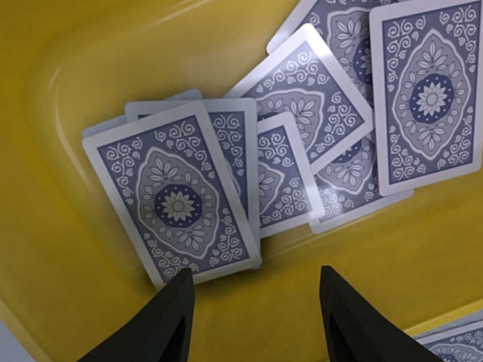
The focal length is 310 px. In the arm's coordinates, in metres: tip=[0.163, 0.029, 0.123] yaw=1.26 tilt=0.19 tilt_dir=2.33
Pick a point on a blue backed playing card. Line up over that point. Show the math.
Blue backed playing card: at (284, 77)
Where the gripper would land: (247, 224)
Error right in the image ≈ 0.019 m
Error up in the image ≈ 0.067 m
Image right, in the arm's axes = (cos(yaw), sin(yaw)) = (cos(1.26), sin(1.26)) = (0.306, 0.952)
Image up, in the arm's axes = (-sin(yaw), cos(yaw)) = (-0.952, 0.306)
Move = error right · image right + error up · image up = 0.019 · (0.306, 0.952) + 0.067 · (-0.952, 0.306) = (-0.058, 0.039) m
Goal = tip + move = (0.163, 0.029) + (-0.058, 0.039) = (0.105, 0.068) m
Distance to move = √((-0.058)² + 0.039²) = 0.070 m
Already lined up (within 0.02 m)? 0.070 ≥ 0.02, so no
